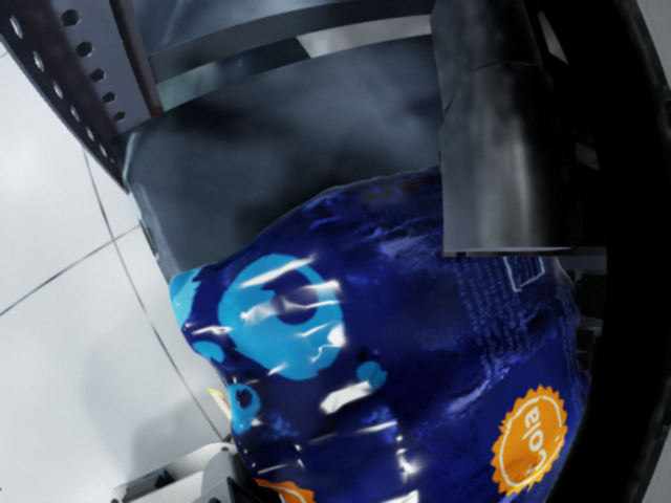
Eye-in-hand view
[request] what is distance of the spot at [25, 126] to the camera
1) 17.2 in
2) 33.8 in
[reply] 2
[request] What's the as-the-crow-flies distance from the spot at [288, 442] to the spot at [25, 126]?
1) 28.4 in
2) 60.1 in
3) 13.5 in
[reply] 2
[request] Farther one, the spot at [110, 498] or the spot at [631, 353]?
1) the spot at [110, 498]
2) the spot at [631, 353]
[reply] 1
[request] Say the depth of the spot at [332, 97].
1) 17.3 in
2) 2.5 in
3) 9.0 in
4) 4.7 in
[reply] 3
